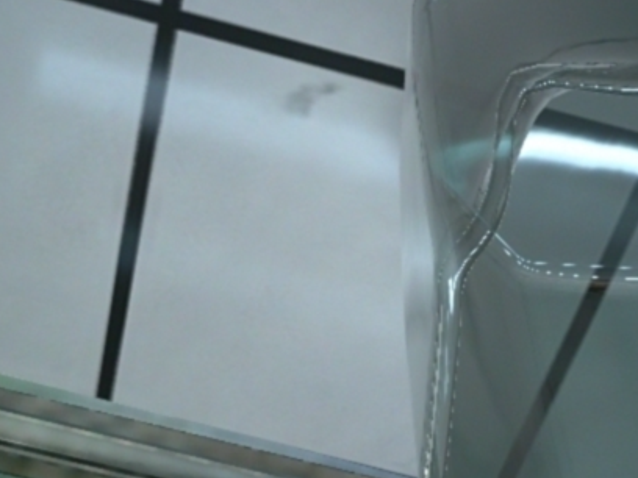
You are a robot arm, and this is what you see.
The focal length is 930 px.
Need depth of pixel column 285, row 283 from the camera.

About 20.5 cm

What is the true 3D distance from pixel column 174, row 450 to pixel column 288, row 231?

About 9.3 cm

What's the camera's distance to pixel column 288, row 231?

About 19.9 cm

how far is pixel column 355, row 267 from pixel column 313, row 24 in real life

About 5.4 cm

